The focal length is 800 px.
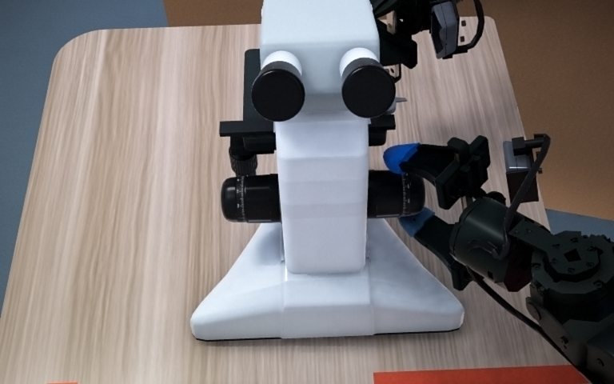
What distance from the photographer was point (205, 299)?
2.507 ft

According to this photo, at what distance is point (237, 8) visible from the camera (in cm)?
150.4

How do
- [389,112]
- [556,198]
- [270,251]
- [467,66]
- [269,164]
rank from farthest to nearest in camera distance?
[556,198] > [467,66] > [269,164] > [270,251] > [389,112]

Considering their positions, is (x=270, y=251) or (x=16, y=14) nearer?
(x=270, y=251)

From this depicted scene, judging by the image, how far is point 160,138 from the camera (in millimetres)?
942

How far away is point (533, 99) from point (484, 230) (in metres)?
0.97

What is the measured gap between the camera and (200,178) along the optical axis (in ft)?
2.97

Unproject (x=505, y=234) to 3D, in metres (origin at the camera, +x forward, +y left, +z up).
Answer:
(0.586, -0.146, -0.031)

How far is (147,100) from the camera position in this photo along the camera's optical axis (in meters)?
0.98

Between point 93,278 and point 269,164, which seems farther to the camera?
point 269,164

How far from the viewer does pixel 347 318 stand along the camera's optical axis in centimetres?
75.3

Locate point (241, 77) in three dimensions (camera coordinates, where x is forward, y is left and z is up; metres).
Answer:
(0.998, 0.081, 0.143)

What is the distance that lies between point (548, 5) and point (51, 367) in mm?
978

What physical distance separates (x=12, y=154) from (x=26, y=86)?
0.22 meters

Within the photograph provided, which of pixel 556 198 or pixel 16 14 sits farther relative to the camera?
pixel 16 14

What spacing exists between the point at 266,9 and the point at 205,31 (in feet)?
1.41

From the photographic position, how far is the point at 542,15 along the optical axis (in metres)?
1.35

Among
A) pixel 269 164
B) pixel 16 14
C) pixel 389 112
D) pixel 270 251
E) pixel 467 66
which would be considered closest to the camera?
pixel 389 112

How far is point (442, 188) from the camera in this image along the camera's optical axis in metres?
0.62

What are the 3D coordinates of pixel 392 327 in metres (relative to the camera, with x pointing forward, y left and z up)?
(0.772, -0.082, -0.131)

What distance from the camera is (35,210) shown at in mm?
885

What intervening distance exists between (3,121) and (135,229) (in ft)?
4.05

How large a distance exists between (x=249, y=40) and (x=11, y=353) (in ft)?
1.59
